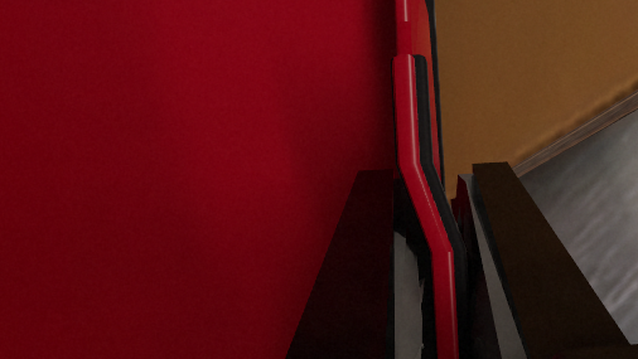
Work out how far the spot at (318, 125) is from the camera's viewpoint. Use inches. Tell me briefly.
Looks like 3.4 in.

Could you estimate how far the spot at (280, 219) is from the camera, in inches? Tell me briefly.
It's about 3.5 in away.

Find the distance between the spot at (283, 304) and the camera. Use inches. Tell me briefly.
It's roughly 3.5 in from the lens.

Range to the spot at (196, 336), in inches? Tell me briefly.
Approximately 3.6 in.

Not the pixel distance, the real one: how far is the spot at (318, 125) from the spot at (283, 304), in inches? Tell me briefly.
About 1.1 in.

From where this photo was taken, how far away is the spot at (221, 38), in inches? Tell me briefly.
Roughly 3.5 in from the viewpoint.

The spot at (34, 161) is how far from the camera, in inches? Tell me briefly.
The depth is 3.7 in.

